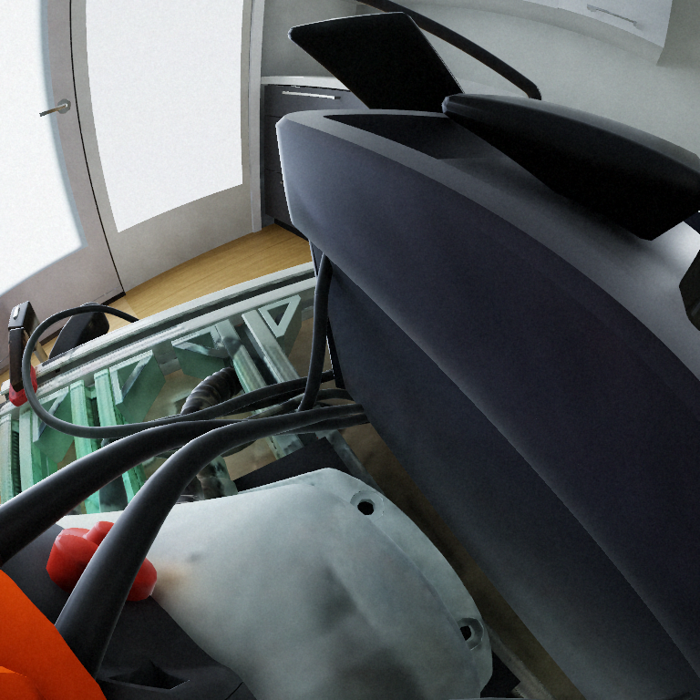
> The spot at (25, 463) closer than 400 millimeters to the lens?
Yes.
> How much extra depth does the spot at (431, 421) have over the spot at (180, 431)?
49 millimeters.
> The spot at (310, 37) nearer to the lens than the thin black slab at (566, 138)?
No.
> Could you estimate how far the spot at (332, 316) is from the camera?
169 millimeters.
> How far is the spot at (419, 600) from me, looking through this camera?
77 millimeters.
